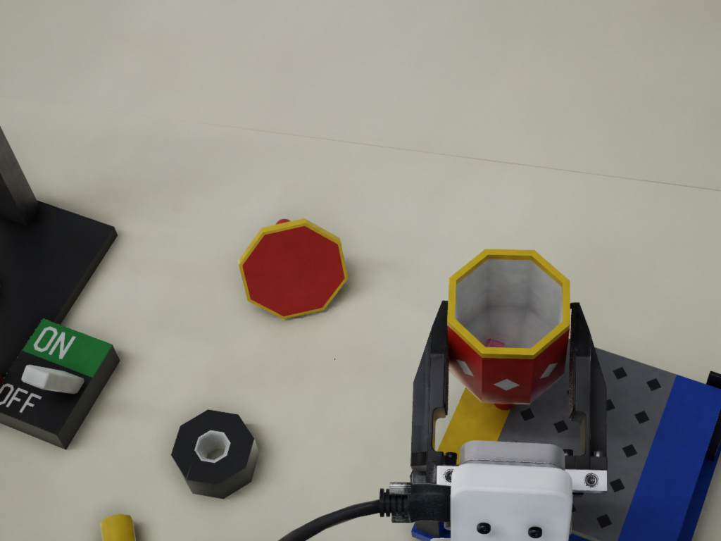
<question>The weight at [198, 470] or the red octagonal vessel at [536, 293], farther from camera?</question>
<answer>the weight</answer>
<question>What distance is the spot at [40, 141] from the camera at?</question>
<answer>0.885 m</answer>
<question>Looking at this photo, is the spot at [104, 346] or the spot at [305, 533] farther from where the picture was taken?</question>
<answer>the spot at [104, 346]</answer>
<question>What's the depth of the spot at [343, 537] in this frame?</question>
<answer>0.712 m</answer>
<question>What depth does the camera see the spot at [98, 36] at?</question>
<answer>0.934 m</answer>
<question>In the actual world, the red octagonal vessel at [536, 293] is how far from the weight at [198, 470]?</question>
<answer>0.228 m</answer>
